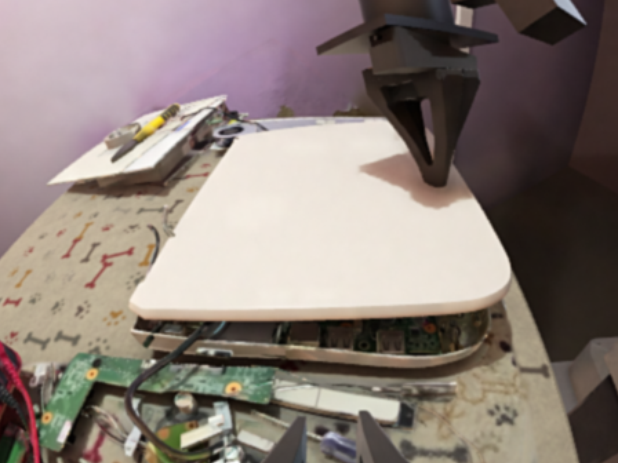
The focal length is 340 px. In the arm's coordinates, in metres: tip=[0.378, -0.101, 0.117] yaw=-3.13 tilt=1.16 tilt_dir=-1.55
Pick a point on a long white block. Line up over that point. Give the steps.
Long white block: at (331, 403)
Where the gripper would land: (330, 461)
Gap right in the picture ≈ -0.001 m
Gap up in the picture ≈ 0.027 m
Picture right, in the arm's axes = (cos(yaw), sin(yaw)) = (cos(-3.13), sin(-3.13)) = (-1.000, -0.012)
Picture up, in the arm's axes = (-sin(yaw), cos(yaw)) = (0.012, -1.000)
Move = gap right · picture right + gap up · picture up = -0.001 · (-1.000, -0.012) + 0.027 · (0.012, -1.000) = (0.001, -0.027) m
Target = tip + move = (0.378, -0.101) + (0.001, -0.027) = (0.379, -0.128) m
Length of the move = √(0.001² + (-0.027)²) = 0.027 m
Lined up already (within 0.02 m)? 0.027 ≥ 0.02, so no
